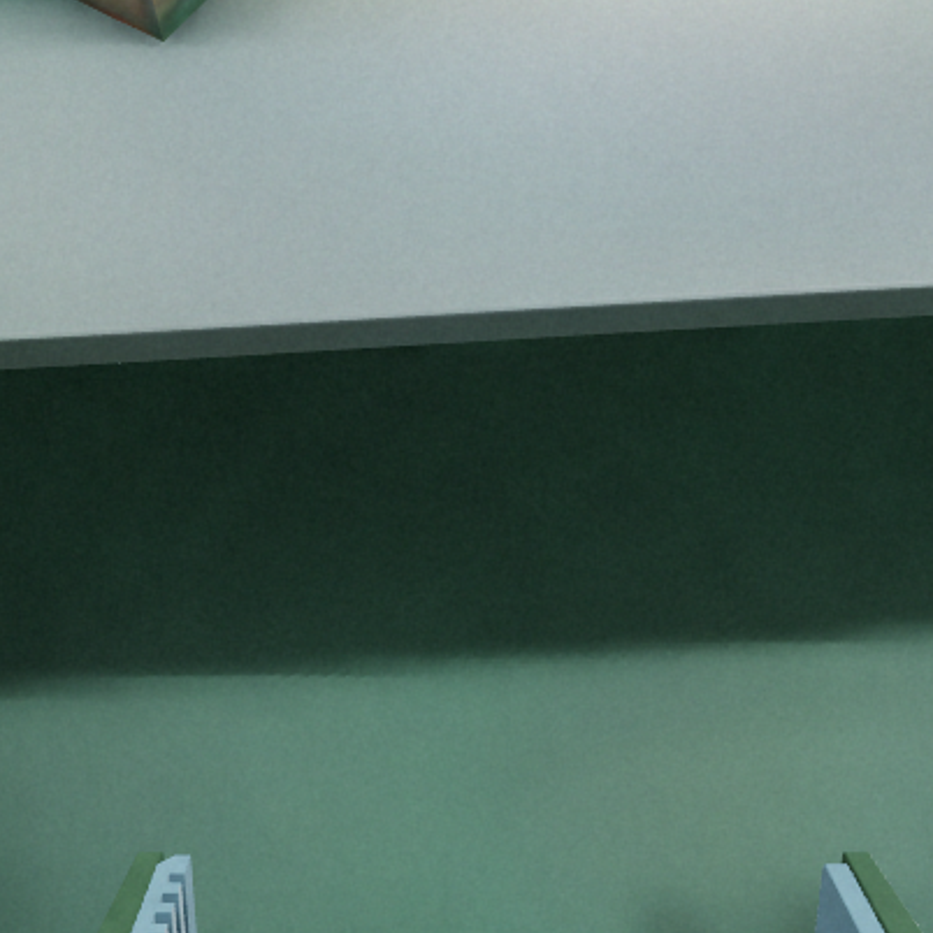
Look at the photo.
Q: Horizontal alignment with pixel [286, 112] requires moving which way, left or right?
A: left
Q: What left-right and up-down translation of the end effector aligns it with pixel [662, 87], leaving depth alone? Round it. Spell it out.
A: right three inches and up five inches
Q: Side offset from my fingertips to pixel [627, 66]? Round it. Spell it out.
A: right three inches
